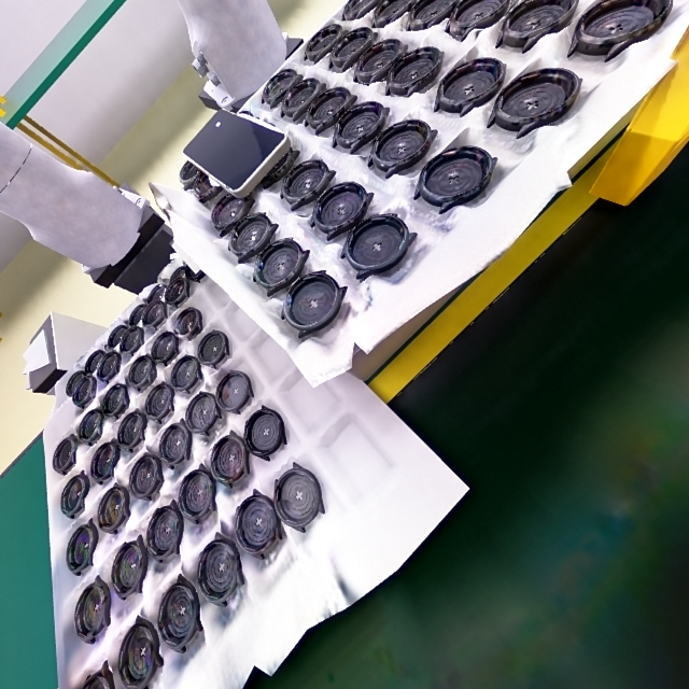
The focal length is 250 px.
Need depth of the black component at (x=102, y=474) from the camera. Measure in centimeters. Answer in a sentence.
=> The black component at (x=102, y=474) sits about 31.9 cm away.
From this vantage point, how far off is the spot at pixel (x=556, y=180)? Measure in centimeters. Tell me briefly.
=> Maybe 13.8 cm.
The spot at pixel (x=234, y=359) is how far from the camera? Measure in centimeters. Answer in a sentence.
=> Its depth is about 29.2 cm.
Say the depth of the spot at pixel (x=195, y=270). Measure in centimeters. Tell me briefly.
=> 31.9 cm.
Would you say the spot at pixel (x=481, y=243) or the spot at pixel (x=515, y=292) is farther from the camera? Answer in a sentence.
=> The spot at pixel (x=515, y=292) is further away.
How much further from the camera does the spot at pixel (x=191, y=523) appear to be than the spot at pixel (x=371, y=117)? Measure in centimeters. Answer in a sentence.
=> The spot at pixel (x=191, y=523) is 3.7 cm farther back.
How far are the spot at pixel (x=191, y=523) and the black component at (x=102, y=474) from each other? Measure in centimeters. Tell me briefly.
=> roughly 16.7 cm
